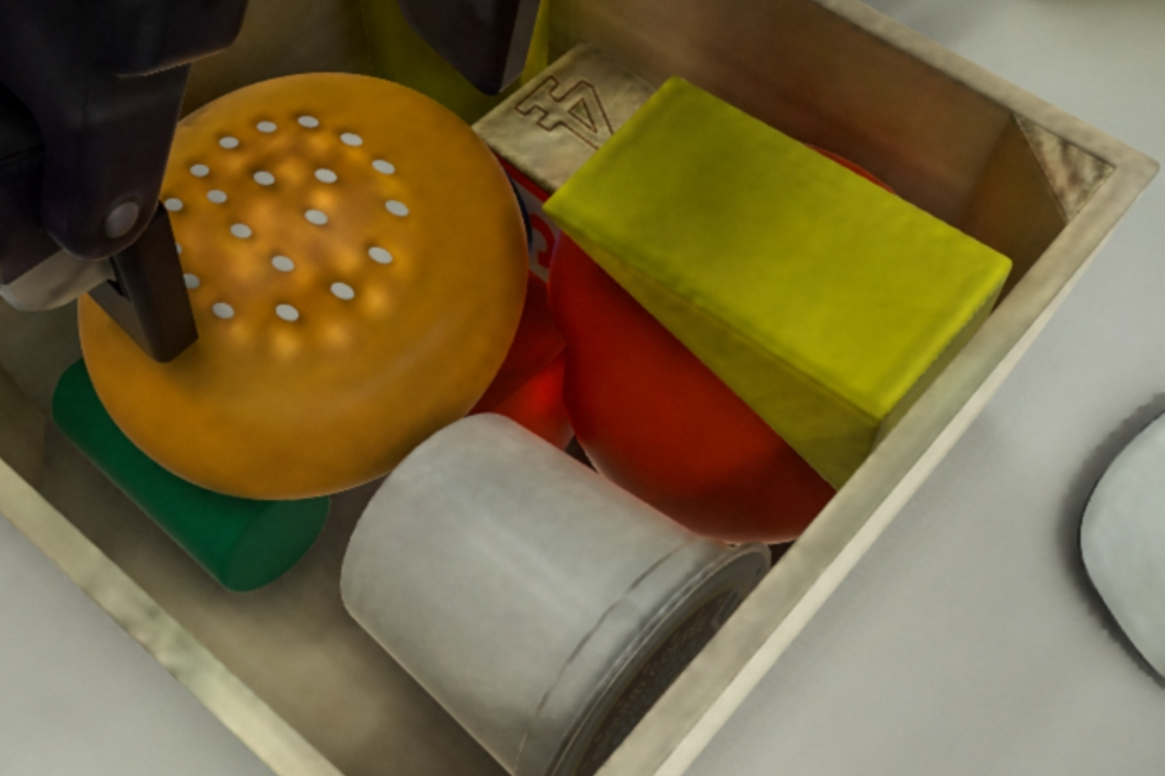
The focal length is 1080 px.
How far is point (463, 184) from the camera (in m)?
0.155
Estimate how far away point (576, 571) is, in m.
0.135
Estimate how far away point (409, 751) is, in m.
0.170
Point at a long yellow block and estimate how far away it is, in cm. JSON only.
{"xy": [883, 313], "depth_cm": 13.5}
